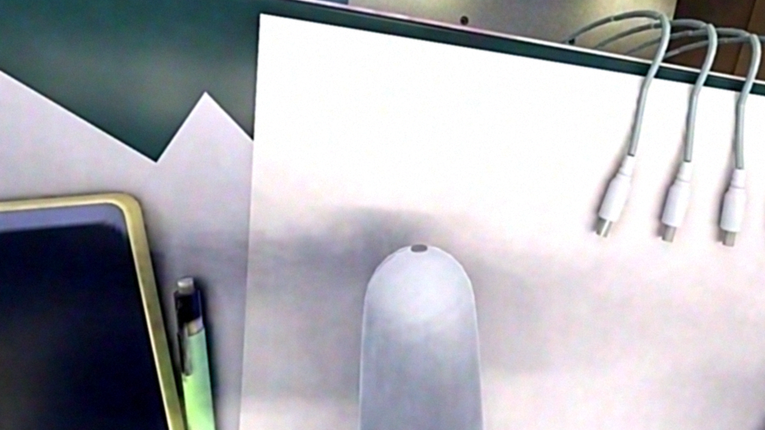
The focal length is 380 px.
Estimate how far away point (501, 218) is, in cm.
20.0
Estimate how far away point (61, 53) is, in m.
0.155
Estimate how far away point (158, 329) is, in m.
0.174
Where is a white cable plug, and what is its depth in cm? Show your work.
Pixel: (616, 206)
Edges: (601, 236), (631, 155)
Apparent span = sqrt((631 - 601)**2 + (236 - 155)**2) = 86 px
True span ~ 4.6 cm
Depth = focal length * true span / apparent span = 380 * 4.6 / 86 = 20.3 cm
